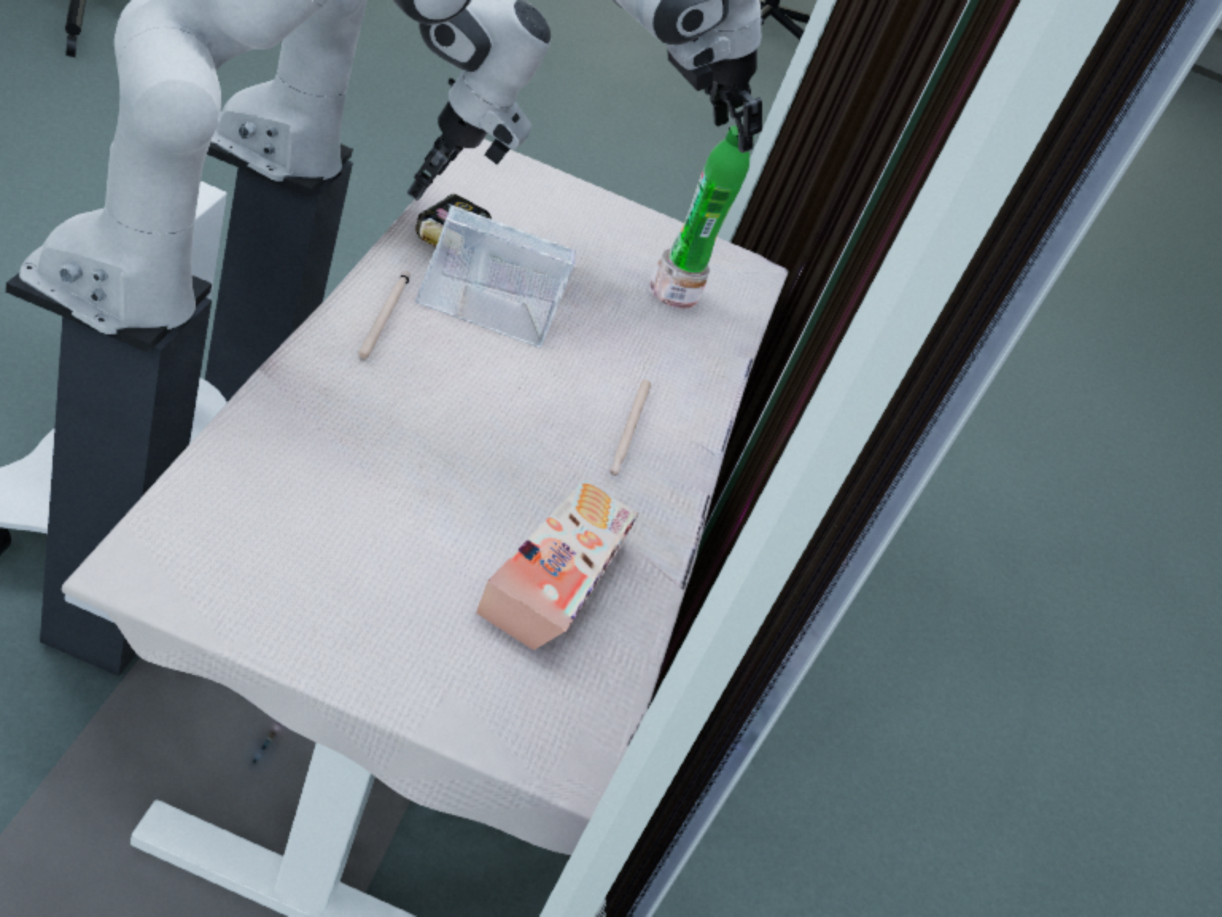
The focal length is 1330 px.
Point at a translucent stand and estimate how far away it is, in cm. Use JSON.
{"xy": [487, 292], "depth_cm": 196.2}
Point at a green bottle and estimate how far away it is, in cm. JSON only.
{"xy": [729, 164], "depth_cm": 202.3}
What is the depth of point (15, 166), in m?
3.108
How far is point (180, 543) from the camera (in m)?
1.484
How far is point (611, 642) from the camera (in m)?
1.565
